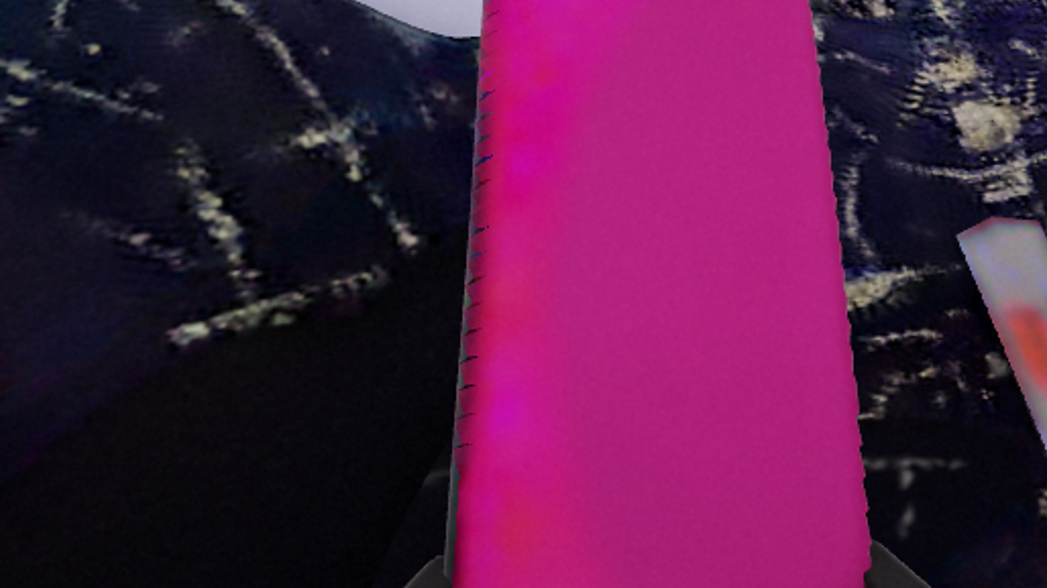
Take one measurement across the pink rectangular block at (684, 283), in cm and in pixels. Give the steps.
True size ≈ 3.8 cm
Edges: (464, 283), (845, 283)
Size in the image = 845 - 464 = 381 px
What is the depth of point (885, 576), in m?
0.10
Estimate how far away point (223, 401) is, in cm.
19.4
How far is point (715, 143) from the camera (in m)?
0.13
